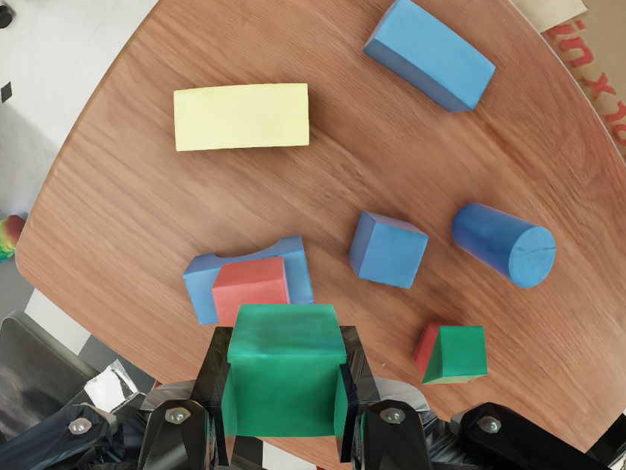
Input: Say which is more distant from the camera: pixel (520, 278) or the green cube at pixel (296, 354).
[1] pixel (520, 278)
[2] the green cube at pixel (296, 354)
Output: 1
Input: Say which is more distant from the camera: the blue cylinder at pixel (472, 231) or the yellow rectangular block at pixel (268, 116).
[1] the blue cylinder
[2] the yellow rectangular block
Output: 1
Input: Say which is more distant from the camera: the blue rectangular block at pixel (413, 34) or the green block at pixel (448, 360).
[1] the green block
[2] the blue rectangular block
Output: 1
Input: Say which is more distant from the camera: pixel (250, 298) or pixel (129, 178).
[1] pixel (129, 178)
[2] pixel (250, 298)
Output: 1
